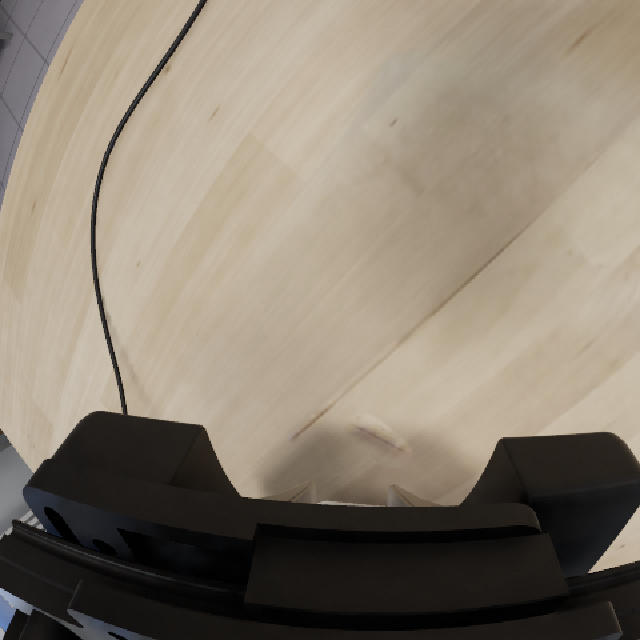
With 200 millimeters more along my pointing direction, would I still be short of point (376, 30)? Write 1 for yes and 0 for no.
0
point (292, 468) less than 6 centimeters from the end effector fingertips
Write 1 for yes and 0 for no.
0
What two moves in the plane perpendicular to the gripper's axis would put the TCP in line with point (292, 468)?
44 millimeters to the left, 72 millimeters down.
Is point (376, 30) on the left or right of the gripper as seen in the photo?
Right.
